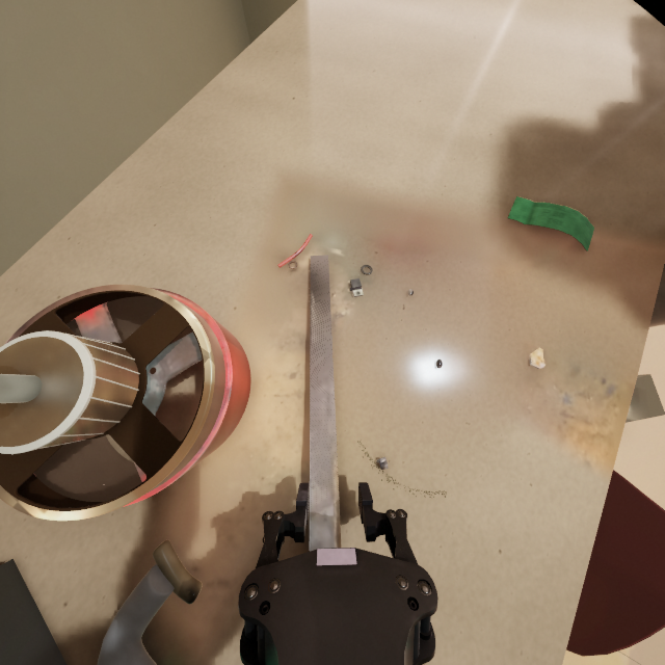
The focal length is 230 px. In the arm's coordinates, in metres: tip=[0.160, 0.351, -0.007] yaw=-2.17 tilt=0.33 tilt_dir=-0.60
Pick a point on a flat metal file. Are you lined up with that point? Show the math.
Flat metal file: pixel (327, 498)
Where the gripper would land: (333, 489)
Error right in the picture ≈ -0.005 m
Error up in the picture ≈ -0.006 m
Picture right, in the arm's axes = (cos(yaw), sin(yaw)) = (cos(-2.17), sin(-2.17)) = (-0.564, -0.826)
Picture up, in the arm's axes = (-sin(yaw), cos(yaw)) = (0.826, -0.564)
Move = error right · picture right + error up · picture up = -0.005 · (-0.564, -0.826) + (-0.006) · (0.826, -0.564) = (-0.002, 0.008) m
Goal = tip + move = (0.160, 0.351) + (-0.002, 0.008) = (0.158, 0.359) m
Length of the move = √((-0.002)² + 0.008²) = 0.008 m
Lined up (within 0.02 m)? 0.008 < 0.02, so yes
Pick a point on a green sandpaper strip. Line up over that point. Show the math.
Green sandpaper strip: pixel (563, 216)
Where the gripper would land: (333, 489)
Error right in the picture ≈ 0.266 m
Error up in the picture ≈ 0.271 m
Picture right, in the arm's axes = (cos(yaw), sin(yaw)) = (cos(-2.17), sin(-2.17)) = (-0.564, -0.826)
Picture up, in the arm's axes = (-sin(yaw), cos(yaw)) = (0.826, -0.564)
Move = error right · picture right + error up · picture up = 0.266 · (-0.564, -0.826) + 0.271 · (0.826, -0.564) = (0.074, -0.373) m
Goal = tip + move = (0.160, 0.351) + (0.074, -0.373) = (0.234, -0.022) m
Length of the move = √(0.074² + (-0.373)²) = 0.380 m
Lined up before moving (within 0.02 m)? 0.380 ≥ 0.02, so no
